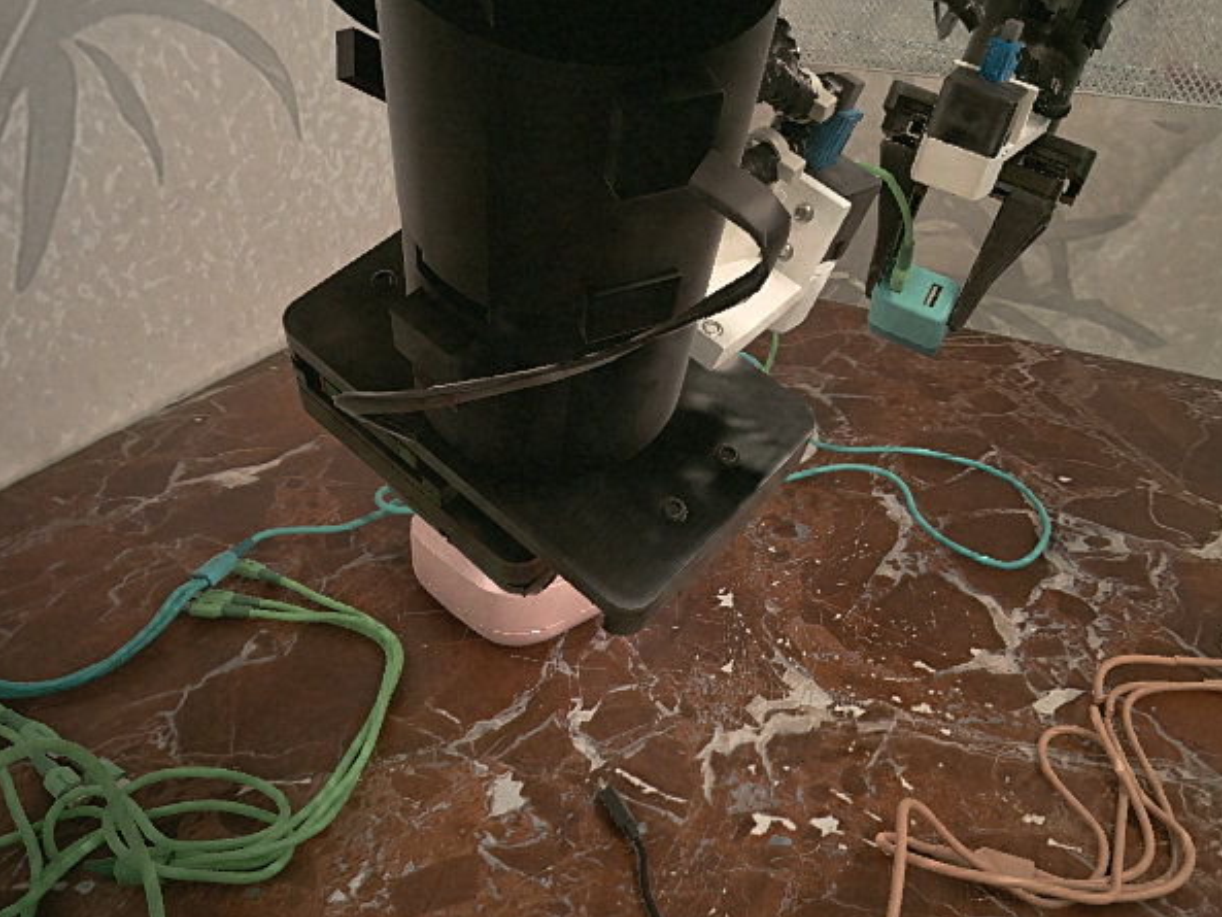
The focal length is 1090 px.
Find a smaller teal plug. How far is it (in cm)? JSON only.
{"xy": [899, 310], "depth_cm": 55.8}
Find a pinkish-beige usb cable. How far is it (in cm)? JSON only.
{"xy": [1070, 891], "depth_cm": 37.0}
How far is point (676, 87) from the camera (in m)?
0.138
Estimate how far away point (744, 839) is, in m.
0.411
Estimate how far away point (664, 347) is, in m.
0.198
